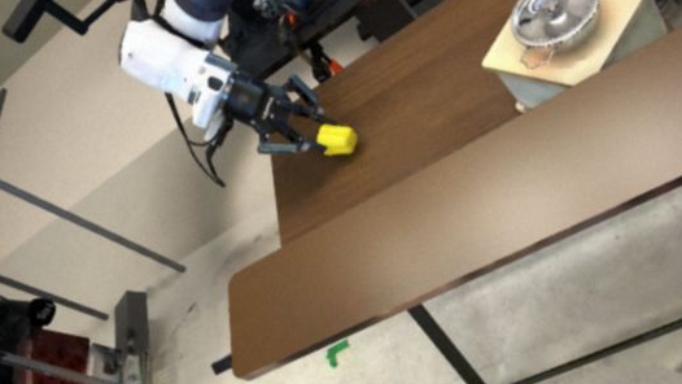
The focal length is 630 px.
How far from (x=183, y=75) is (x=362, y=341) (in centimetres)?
103.2

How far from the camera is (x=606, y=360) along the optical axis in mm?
1342

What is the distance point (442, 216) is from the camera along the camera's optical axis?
2.280 ft

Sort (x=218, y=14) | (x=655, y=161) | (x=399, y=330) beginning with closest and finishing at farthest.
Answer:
(x=655, y=161), (x=218, y=14), (x=399, y=330)

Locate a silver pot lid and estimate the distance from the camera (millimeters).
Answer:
(530, 21), 721 millimeters

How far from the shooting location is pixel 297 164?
1082 millimetres

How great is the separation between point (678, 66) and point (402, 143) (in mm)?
420

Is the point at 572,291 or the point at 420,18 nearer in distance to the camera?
the point at 420,18

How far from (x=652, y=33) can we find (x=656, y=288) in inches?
30.70

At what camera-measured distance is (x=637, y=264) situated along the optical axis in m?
1.39

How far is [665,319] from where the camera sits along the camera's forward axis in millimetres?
1309

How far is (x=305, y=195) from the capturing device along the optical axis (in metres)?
1.04

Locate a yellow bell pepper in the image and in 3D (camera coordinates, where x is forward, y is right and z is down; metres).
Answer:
(344, 144), at (0.981, 0.004, -0.075)

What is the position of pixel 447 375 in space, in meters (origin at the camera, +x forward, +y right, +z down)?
(1.536, 0.256, 0.441)

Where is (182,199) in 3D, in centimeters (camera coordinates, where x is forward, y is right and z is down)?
(257.3, -66.1, 2.9)

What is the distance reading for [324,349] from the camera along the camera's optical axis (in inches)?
70.54

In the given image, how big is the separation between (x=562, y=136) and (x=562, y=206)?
79 mm

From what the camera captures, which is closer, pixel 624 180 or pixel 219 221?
pixel 624 180

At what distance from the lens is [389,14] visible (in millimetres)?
1192
